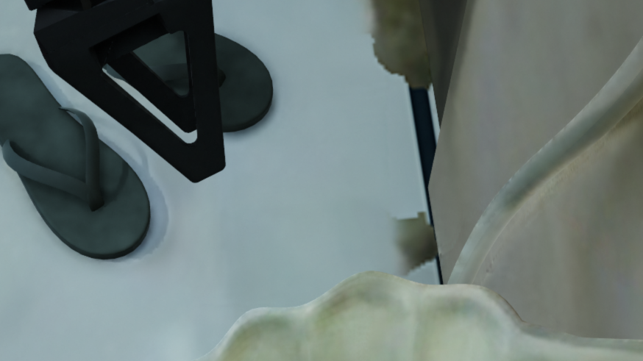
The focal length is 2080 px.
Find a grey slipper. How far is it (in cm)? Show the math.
Location: (99, 210)
Edges: (23, 184), (94, 125)
Span in pixels = √((94 - 23)² + (184 - 125)²) = 92 px
True span ≈ 9.4 cm
Depth = focal length × true span / span in pixels = 2080 × 9.4 / 92 = 212.5 cm
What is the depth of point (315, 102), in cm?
217.2
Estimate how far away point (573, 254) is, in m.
1.470
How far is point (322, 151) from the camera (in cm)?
215.1
